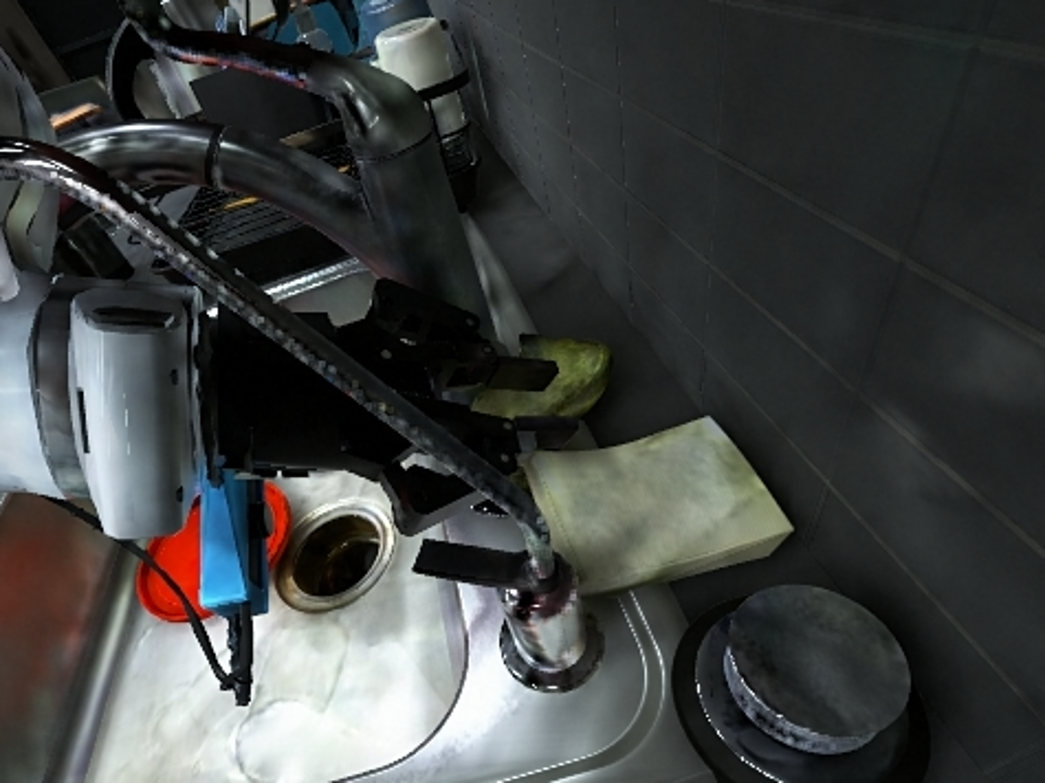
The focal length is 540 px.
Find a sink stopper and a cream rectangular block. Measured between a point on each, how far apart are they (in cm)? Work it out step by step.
Sink stopper: pixel (812, 691), depth ≈ 16.8 cm
Cream rectangular block: pixel (667, 524), depth ≈ 24.2 cm
Difference in the image plane ≈ 4.7 cm
Depth difference = 24.2 − 16.8 = 7.4 cm
Total distance = √(difference in the image plane² + depth difference²) = √(4.7² + 7.4²) = 8.8 cm
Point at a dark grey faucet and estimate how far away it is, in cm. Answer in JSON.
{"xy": [368, 117], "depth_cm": 25.0}
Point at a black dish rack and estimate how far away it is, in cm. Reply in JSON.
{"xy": [425, 95], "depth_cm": 47.7}
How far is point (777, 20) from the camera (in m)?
0.16
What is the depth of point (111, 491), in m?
0.15
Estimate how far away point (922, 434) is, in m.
0.16
